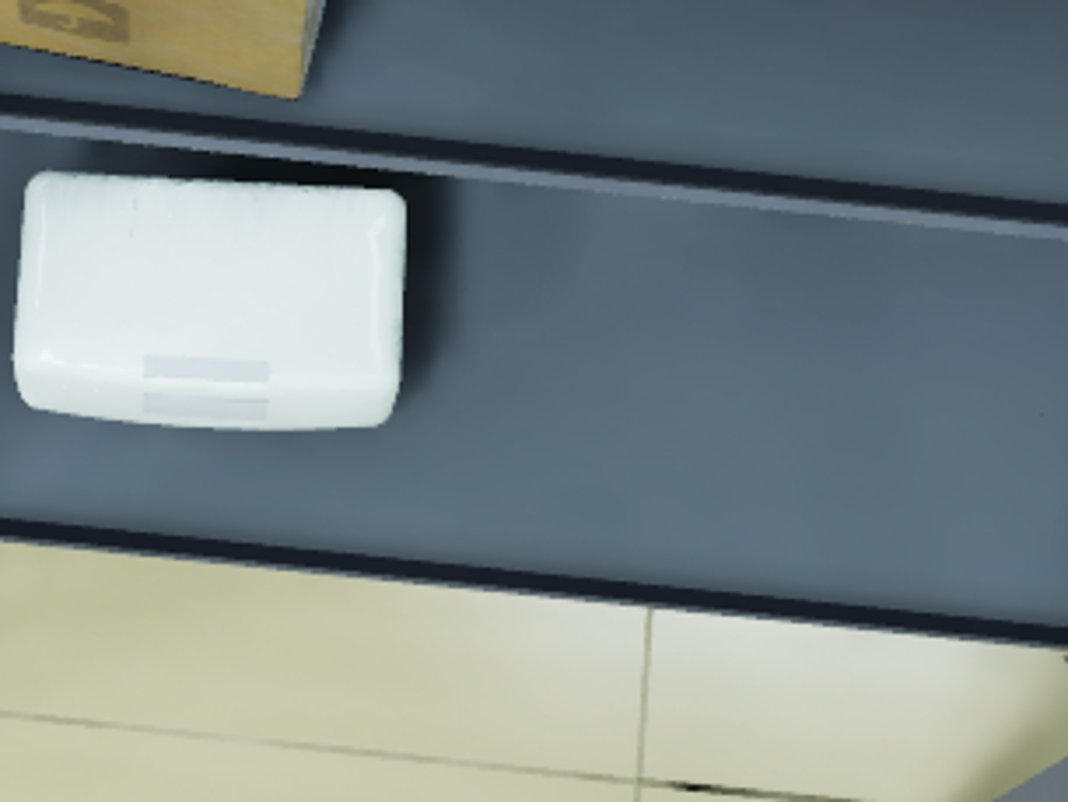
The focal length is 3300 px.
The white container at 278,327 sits 1.67 m from the camera.
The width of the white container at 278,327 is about 0.13 m.
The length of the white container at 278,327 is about 0.20 m.
